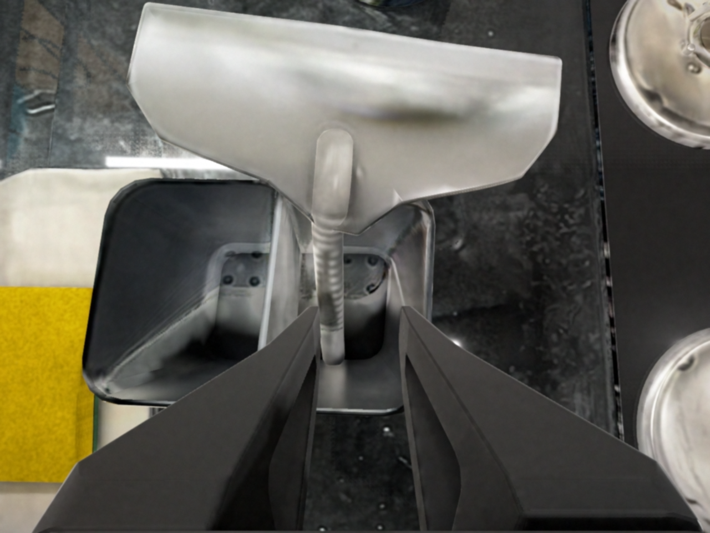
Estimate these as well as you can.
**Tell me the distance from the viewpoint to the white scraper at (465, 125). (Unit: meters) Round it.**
0.14 m

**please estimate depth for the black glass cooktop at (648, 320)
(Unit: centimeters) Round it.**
25 cm

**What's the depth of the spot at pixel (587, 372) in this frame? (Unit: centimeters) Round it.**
25 cm

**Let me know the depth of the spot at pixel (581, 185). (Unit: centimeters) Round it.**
27 cm

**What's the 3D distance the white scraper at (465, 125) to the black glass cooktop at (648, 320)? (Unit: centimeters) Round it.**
20 cm

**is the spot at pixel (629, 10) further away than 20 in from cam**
No

